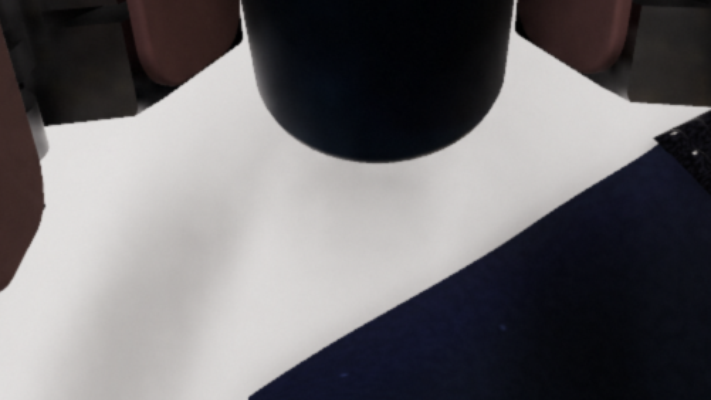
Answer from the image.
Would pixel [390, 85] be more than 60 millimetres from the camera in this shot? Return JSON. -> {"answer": true}
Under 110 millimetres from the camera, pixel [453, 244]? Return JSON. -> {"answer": false}
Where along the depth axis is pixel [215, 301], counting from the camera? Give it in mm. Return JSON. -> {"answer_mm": 208}
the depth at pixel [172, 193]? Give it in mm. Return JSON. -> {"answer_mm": 227}
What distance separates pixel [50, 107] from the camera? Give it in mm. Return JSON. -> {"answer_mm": 108}
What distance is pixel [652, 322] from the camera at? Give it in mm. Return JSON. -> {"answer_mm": 191}
